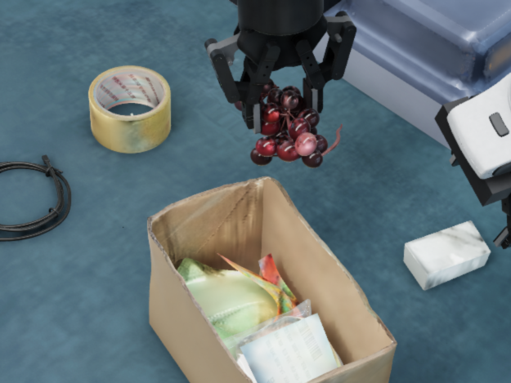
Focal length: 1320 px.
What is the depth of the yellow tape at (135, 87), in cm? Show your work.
Actual size ≈ 10.5 cm
Edge pixels: (129, 65), (129, 153)
Size in the image = 153 − 65 = 88 px
Distance from the camera = focal length × actual size ÷ size in the image = 1320 × 10.5 ÷ 88 = 157.5 cm
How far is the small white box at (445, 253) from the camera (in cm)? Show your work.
Actual size ≈ 8.8 cm
Edge pixels: (409, 269), (483, 238)
Size in the image = √((483 − 409)² + (269 − 238)²) = 80 px
Distance from the camera = focal length × actual size ÷ size in the image = 1320 × 8.8 ÷ 80 = 145.2 cm
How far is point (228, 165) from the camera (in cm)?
150.4
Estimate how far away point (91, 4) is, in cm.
167.3
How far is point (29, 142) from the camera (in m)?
1.51
